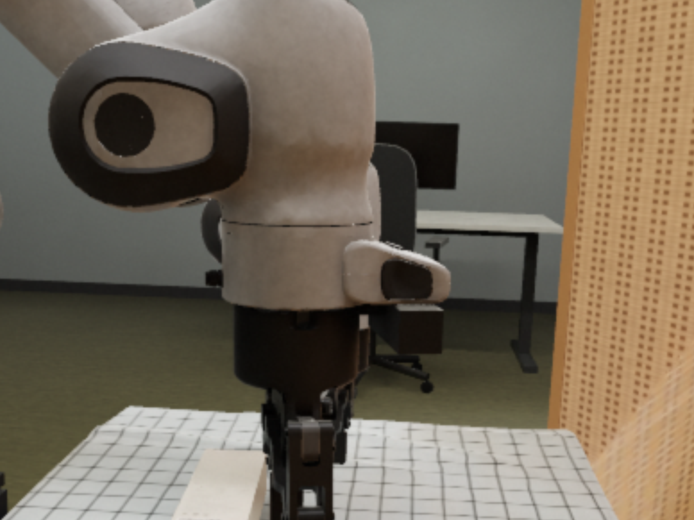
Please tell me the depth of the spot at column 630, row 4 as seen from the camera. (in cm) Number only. 174
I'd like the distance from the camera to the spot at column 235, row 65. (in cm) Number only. 52
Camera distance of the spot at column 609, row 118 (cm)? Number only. 179
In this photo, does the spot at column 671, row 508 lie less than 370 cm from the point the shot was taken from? yes
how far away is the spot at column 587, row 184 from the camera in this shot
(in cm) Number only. 184
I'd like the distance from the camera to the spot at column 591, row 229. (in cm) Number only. 184
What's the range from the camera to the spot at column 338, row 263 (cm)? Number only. 54
